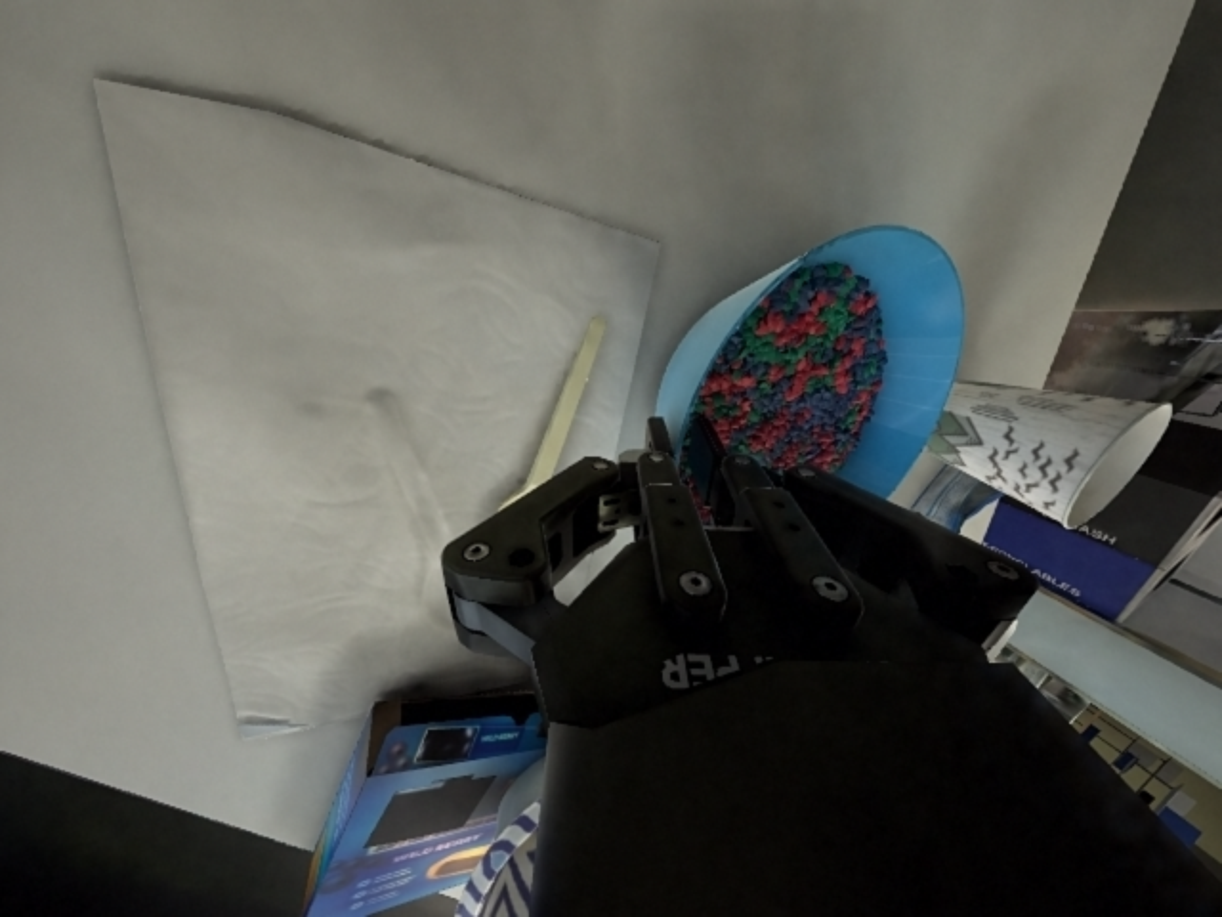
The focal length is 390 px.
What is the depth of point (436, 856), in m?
0.253
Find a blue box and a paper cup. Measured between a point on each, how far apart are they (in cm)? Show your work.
Blue box: pixel (459, 780), depth: about 22.6 cm
Paper cup: pixel (1047, 430), depth: about 24.4 cm
Offset across the image: about 41.6 cm
Depth offset = 24.4 - 22.6 = 1.8 cm
Distance = sqrt(offset across the image^2 + depth offset^2) = sqrt(41.6^2 + 1.8^2) = 41.6 cm
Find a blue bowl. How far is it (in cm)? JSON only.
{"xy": [925, 277], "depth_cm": 17.8}
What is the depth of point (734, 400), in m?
0.191
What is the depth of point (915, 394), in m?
0.222
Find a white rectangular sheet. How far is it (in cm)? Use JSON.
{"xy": [361, 426], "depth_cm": 16.2}
